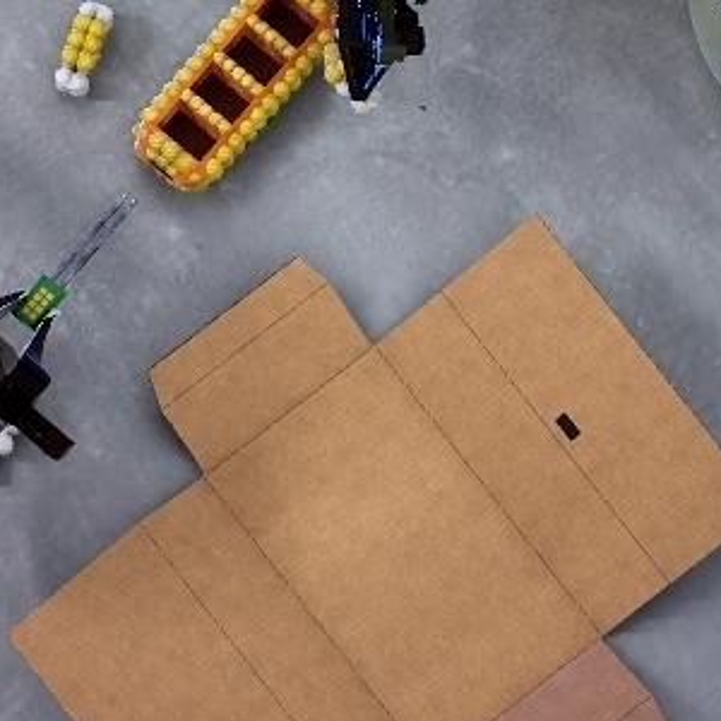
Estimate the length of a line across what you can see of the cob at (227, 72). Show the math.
Physical size ≈ 7.3 cm
Opposite edges: (199, 47), (276, 115)
Size in pixels = √((276 − 199)² + (115 − 47)²) = 103 px
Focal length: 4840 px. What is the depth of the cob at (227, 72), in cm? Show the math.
Depth = focal length × physical size / size in pixels = 4840 × 7.3 / 103 = 343.0 cm
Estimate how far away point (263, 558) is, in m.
3.427
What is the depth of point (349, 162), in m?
3.474
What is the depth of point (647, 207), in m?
3.484
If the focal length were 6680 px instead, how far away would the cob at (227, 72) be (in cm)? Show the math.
Depth = focal length × physical size / size in pixels = 6680 × 7.3 / 103 = 473.4 cm
